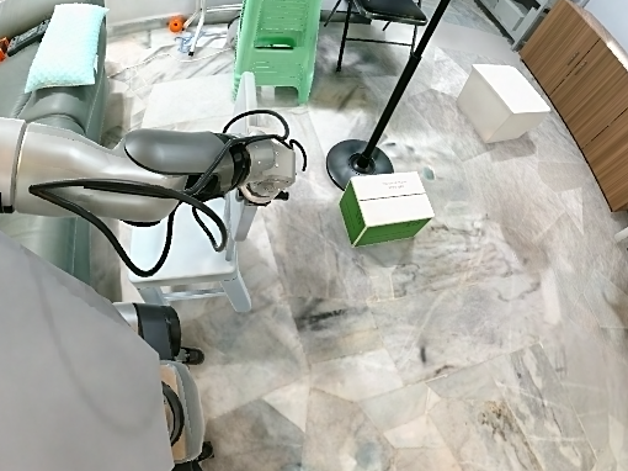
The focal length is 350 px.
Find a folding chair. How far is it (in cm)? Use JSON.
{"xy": [378, 6], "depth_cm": 142.7}
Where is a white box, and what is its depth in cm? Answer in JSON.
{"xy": [507, 94], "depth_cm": 158.6}
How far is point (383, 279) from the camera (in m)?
1.31
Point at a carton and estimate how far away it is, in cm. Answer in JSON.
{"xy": [371, 202], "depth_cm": 120.0}
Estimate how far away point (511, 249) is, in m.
1.53
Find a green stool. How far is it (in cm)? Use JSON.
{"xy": [285, 22], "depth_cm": 116.5}
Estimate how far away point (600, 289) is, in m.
1.62
